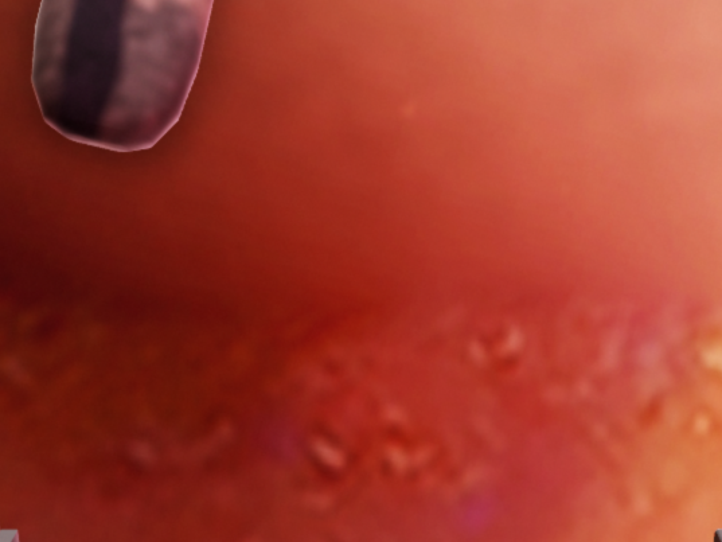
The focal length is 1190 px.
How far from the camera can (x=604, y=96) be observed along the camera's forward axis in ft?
0.84

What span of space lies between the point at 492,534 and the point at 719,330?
0.07 metres

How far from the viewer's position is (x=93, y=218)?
232 mm

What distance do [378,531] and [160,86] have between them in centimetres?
9.8

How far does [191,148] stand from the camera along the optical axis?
0.777 feet

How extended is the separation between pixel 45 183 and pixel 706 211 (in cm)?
13.9

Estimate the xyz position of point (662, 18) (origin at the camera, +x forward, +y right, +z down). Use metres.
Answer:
(0.259, 0.066, -0.055)

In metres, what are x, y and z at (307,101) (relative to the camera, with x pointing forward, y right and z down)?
(0.242, -0.011, -0.034)

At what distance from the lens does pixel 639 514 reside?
0.25 metres

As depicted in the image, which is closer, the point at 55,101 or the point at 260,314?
the point at 55,101

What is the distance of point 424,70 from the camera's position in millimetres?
248

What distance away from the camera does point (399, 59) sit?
0.25 m

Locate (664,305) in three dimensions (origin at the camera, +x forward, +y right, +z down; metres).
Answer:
(0.256, 0.066, 0.008)

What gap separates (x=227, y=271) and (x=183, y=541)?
0.05 m

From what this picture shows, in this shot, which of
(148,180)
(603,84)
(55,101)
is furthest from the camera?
(603,84)

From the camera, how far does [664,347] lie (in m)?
0.26

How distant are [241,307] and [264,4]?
0.06 m

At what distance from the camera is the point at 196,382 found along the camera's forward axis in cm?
23.5

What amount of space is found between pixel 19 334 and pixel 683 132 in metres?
0.14

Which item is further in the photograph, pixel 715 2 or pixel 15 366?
pixel 715 2

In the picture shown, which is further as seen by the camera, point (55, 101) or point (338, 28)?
point (338, 28)

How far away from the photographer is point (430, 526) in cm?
24.3

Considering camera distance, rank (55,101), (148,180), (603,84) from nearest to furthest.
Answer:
(55,101)
(148,180)
(603,84)
